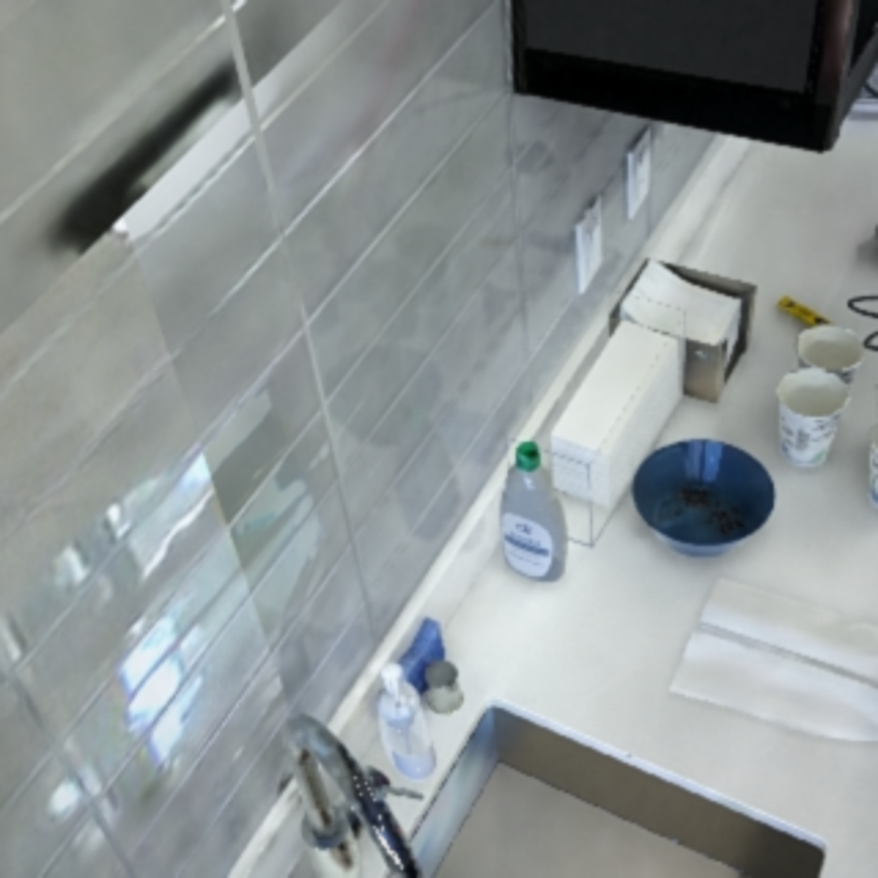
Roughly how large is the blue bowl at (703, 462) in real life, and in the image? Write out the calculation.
Actual size ~ 15.7 cm
Edges: (660, 450), (747, 537)
Apparent size = sqrt((747 - 660)**2 + (537 - 450)**2) = 123 px
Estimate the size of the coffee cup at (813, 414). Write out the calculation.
Actual size ~ 13.1 cm
Edges: (813, 367), (813, 465)
Apparent size = 465 - 367 = 98 px
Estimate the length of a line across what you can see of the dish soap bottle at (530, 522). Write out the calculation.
Actual size ~ 8.5 cm
Edges: (500, 522), (565, 522)
Apparent size = 565 - 500 = 65 px
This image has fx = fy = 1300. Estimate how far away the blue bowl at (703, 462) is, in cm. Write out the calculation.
Depth = focal length * actual size / apparent size = 1300 * 15.7 / 123 = 165.9 cm
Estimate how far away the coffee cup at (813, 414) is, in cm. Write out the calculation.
Depth = focal length * actual size / apparent size = 1300 * 13.1 / 98 = 173.8 cm
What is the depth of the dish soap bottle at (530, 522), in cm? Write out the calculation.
Depth = focal length * actual size / apparent size = 1300 * 8.5 / 65 = 170.0 cm
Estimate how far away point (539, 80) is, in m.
1.341
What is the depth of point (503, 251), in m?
1.486
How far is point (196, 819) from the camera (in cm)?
126.0
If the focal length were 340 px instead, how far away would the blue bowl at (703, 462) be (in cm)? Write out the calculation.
Depth = focal length * actual size / apparent size = 340 * 15.7 / 123 = 43.4 cm
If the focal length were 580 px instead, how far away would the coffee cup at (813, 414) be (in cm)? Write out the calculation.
Depth = focal length * actual size / apparent size = 580 * 13.1 / 98 = 77.5 cm
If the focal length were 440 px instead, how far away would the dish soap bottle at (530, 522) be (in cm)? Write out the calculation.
Depth = focal length * actual size / apparent size = 440 * 8.5 / 65 = 57.5 cm
